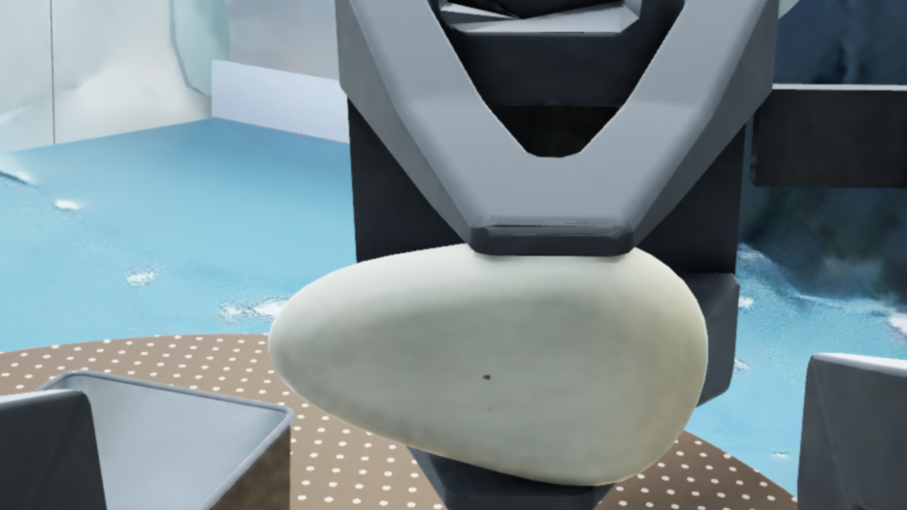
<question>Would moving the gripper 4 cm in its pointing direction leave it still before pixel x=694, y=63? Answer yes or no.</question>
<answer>Yes</answer>
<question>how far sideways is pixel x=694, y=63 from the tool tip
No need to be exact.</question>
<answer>Right by 3 cm</answer>
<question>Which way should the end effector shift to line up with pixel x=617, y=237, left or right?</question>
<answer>Right</answer>
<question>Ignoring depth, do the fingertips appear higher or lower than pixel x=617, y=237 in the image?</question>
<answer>Lower</answer>
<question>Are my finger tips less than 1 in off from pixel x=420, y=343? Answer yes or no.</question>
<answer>Yes</answer>
